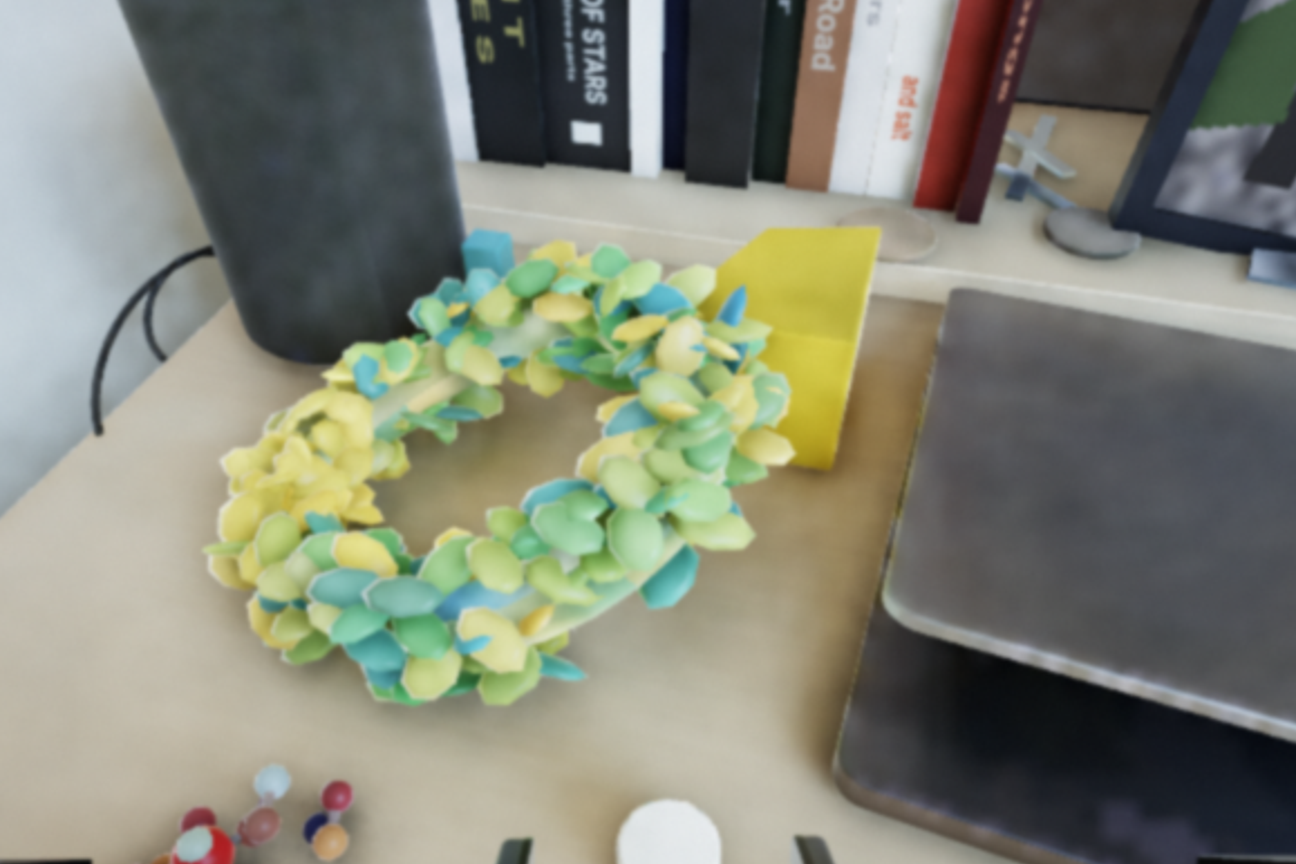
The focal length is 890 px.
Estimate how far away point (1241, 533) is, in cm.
24.0
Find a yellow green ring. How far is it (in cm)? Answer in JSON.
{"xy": [571, 529], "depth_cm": 23.4}
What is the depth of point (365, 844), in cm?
24.1
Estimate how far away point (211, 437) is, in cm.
35.9
